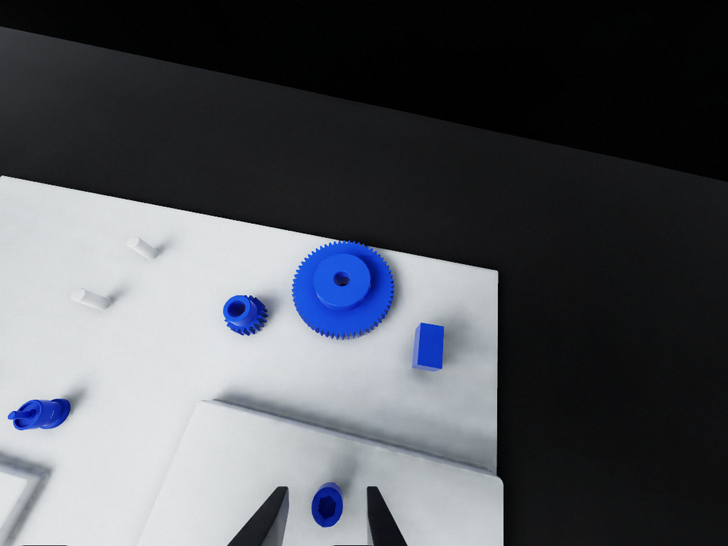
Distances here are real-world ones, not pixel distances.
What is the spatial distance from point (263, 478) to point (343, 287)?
0.10m

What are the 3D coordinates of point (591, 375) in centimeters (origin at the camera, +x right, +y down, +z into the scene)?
(13.3, 5.9, 17.1)

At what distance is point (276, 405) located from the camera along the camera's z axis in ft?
0.52

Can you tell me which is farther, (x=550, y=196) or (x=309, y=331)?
(x=550, y=196)

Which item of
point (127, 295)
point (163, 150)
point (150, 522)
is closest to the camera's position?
point (150, 522)

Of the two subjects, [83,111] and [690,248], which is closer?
[690,248]

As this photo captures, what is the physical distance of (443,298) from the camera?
18.2 cm

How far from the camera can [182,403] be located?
0.16 meters

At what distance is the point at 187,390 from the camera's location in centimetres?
15.9

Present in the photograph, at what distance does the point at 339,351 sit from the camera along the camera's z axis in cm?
16.9

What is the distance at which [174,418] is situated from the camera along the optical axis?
15.4 centimetres

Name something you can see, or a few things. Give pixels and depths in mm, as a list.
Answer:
- large blue gear (332, 319): 166 mm
- blue stepped cylinder (48, 417): 144 mm
- small blue gear (238, 320): 154 mm

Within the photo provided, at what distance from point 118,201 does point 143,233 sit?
0.129 feet

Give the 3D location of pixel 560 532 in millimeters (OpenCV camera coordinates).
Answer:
(93, 123, 144)

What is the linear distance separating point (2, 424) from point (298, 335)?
0.16m

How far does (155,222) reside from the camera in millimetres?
202

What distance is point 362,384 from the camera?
162 mm

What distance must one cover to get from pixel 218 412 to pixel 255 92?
28.0 cm
